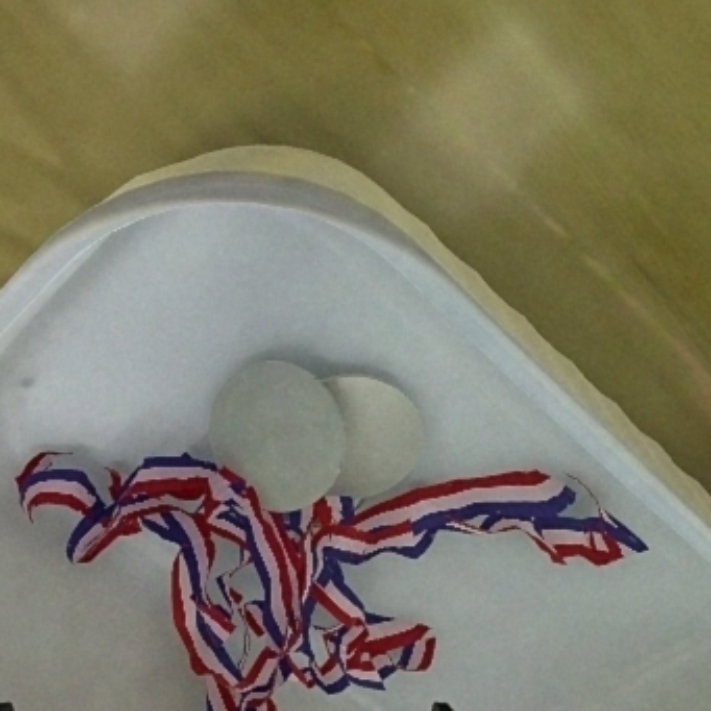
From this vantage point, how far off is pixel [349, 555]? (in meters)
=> 0.201 m.
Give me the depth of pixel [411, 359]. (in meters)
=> 0.197 m.
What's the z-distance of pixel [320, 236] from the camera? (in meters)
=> 0.178 m.
